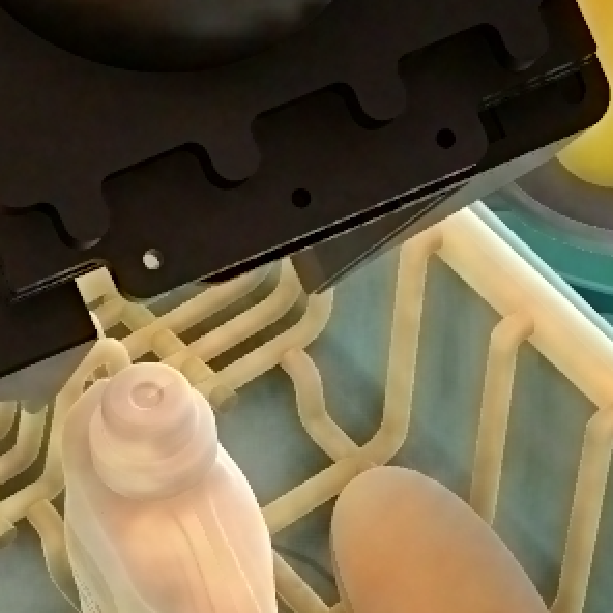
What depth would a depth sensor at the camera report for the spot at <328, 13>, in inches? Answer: 18.9
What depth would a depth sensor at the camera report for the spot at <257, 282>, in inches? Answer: 28.1
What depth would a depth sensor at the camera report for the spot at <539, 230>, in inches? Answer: 28.0
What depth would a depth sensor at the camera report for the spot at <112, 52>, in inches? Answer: 18.4
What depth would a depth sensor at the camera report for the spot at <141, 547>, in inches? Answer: 23.4
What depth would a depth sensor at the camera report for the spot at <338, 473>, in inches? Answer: 27.5
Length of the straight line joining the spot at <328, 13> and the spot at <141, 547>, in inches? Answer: 5.5
